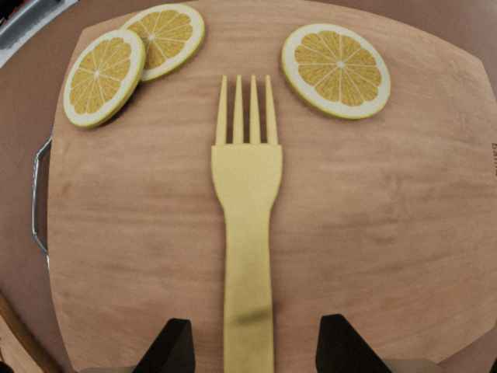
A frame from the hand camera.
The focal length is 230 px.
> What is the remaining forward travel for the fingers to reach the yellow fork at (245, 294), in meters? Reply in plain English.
For the fingertips to be even with the yellow fork at (245, 294), the arm must advance 0.023 m.
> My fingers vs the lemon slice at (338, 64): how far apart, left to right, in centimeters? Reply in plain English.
The horizontal offset in the image from the tool tip to the lemon slice at (338, 64) is 4.1 cm to the right.
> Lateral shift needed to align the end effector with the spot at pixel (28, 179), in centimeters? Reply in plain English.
Lining my fingers up with the spot at pixel (28, 179) takes a sideways move of 16.5 cm to the left.
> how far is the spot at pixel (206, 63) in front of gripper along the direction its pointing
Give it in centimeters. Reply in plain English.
Looking down the gripper's axis, the fingertips are behind the spot at pixel (206, 63) by 3.0 cm.
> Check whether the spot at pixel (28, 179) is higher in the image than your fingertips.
Yes.
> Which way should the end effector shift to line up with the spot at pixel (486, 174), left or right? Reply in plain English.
The spot at pixel (486, 174) lies to the gripper's right.
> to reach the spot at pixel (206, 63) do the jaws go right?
No
